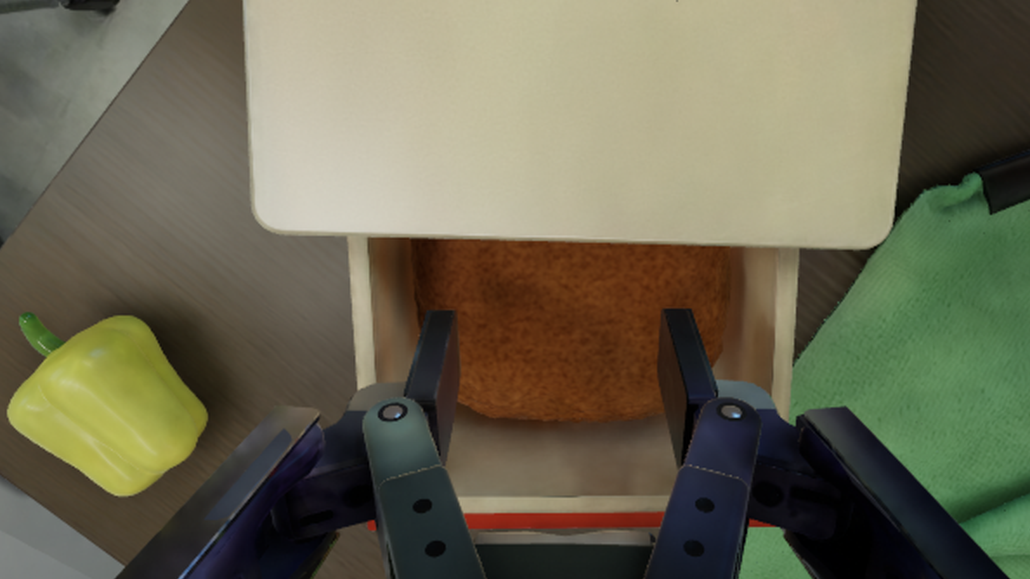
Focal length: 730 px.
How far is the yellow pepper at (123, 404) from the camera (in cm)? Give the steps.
Physical size ≈ 6.7 cm
Edge pixels: (29, 342), (192, 451)
Size in the image = √((192 − 29)² + (451 − 342)²) = 196 px
Depth = focal length × physical size / size in the image = 730 × 6.7 / 196 = 25.0 cm
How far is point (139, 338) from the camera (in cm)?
26.8
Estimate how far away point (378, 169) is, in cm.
16.7
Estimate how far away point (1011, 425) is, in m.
0.29
